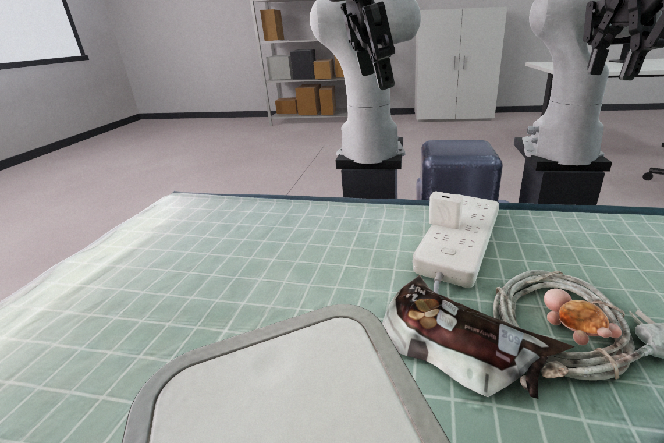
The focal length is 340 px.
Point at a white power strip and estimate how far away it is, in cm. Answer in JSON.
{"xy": [457, 265], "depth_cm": 47.1}
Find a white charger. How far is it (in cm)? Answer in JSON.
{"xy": [442, 208], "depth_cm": 55.1}
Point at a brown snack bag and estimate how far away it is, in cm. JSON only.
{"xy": [437, 330], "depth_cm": 37.9}
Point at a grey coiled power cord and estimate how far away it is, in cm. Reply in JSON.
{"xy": [662, 339], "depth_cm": 36.3}
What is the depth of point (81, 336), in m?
0.42
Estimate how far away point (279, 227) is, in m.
0.64
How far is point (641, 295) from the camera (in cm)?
45.2
